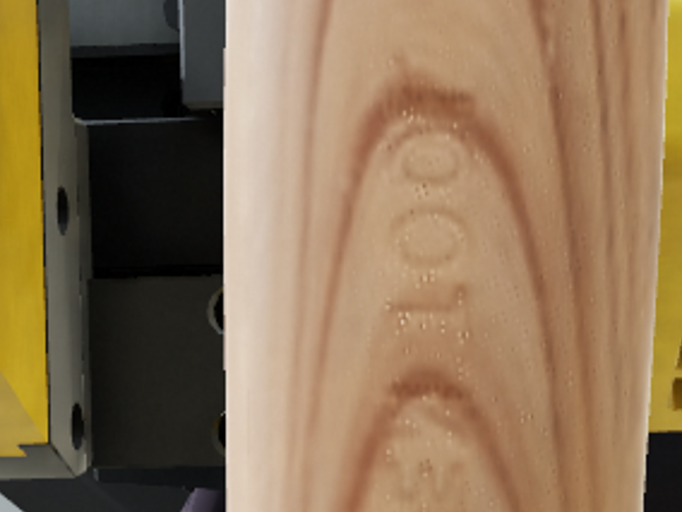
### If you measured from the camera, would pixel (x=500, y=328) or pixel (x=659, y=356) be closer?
pixel (x=500, y=328)

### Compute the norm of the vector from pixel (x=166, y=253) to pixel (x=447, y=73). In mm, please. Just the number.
125

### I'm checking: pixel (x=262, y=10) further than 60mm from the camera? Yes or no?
Yes.

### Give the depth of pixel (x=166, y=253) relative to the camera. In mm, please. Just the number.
199

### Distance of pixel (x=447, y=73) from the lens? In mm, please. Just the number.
77

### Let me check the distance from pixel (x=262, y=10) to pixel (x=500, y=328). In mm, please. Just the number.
20

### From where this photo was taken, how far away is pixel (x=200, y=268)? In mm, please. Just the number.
199

